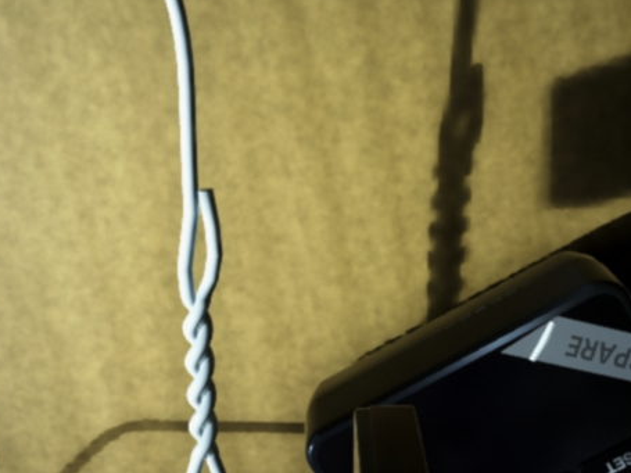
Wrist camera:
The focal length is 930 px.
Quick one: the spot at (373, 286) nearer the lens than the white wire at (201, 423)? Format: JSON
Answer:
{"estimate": false}
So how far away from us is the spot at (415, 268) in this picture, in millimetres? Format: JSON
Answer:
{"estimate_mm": 159}
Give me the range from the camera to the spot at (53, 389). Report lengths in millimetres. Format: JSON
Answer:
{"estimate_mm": 165}
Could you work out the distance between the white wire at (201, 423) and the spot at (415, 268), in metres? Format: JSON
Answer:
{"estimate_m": 0.05}
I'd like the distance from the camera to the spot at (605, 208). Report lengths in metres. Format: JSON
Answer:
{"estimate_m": 0.16}
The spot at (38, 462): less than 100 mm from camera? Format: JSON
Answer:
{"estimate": false}
